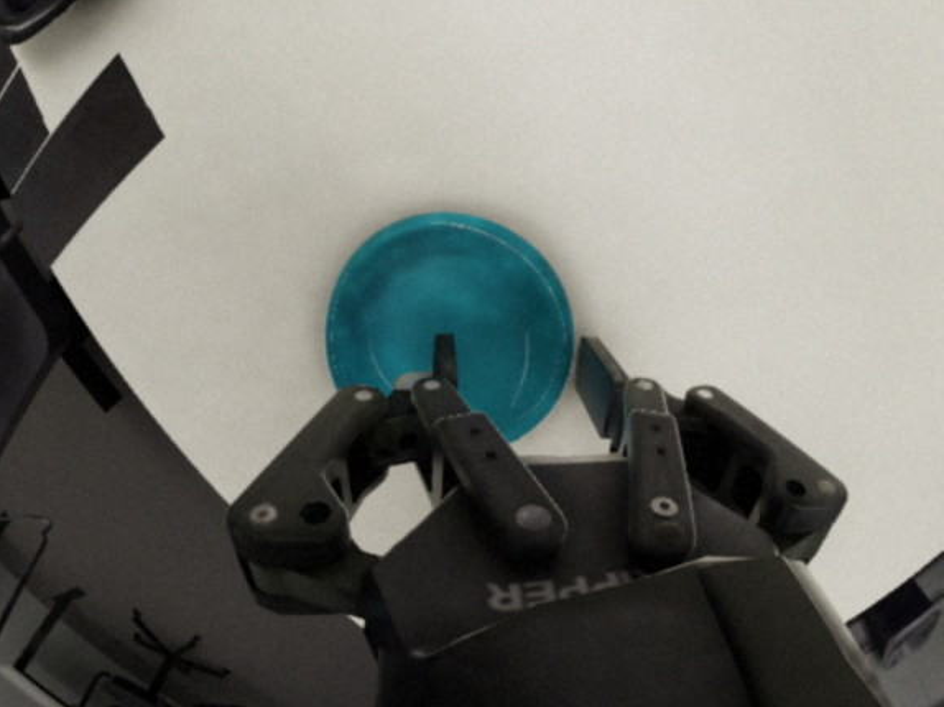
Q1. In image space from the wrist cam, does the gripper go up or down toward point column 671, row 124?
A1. Up

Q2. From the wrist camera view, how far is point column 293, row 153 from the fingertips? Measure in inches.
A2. 4.4 in

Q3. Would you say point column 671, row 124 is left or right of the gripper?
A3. Right

